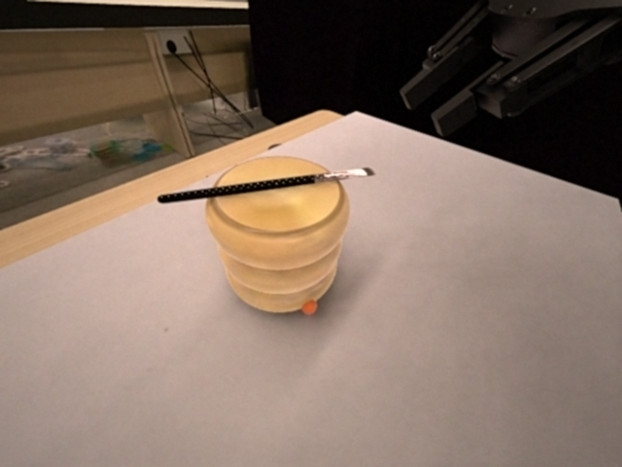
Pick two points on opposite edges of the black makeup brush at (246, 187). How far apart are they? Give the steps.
Real size ~ 14.7 cm
Endpoints: (157, 199), (373, 171)
Size in the image = sqrt((373 - 157)**2 + (199 - 171)**2) = 218 px
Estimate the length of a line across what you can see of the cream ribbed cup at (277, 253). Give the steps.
Real size ~ 9.1 cm
Endpoints: (221, 261), (341, 244)
Size in the image = sqrt((341 - 221)**2 + (261 - 244)**2) = 121 px
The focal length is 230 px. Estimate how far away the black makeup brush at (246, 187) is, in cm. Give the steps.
Distance from the camera = focal length * real size / size in the image = 230 * 14.7 / 218 = 15.5 cm
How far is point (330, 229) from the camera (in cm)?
14.0
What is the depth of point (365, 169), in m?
0.17
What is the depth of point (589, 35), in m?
0.09
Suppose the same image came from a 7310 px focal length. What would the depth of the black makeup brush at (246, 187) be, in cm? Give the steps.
Distance from the camera = focal length * real size / size in the image = 7310 * 14.7 / 218 = 492.9 cm
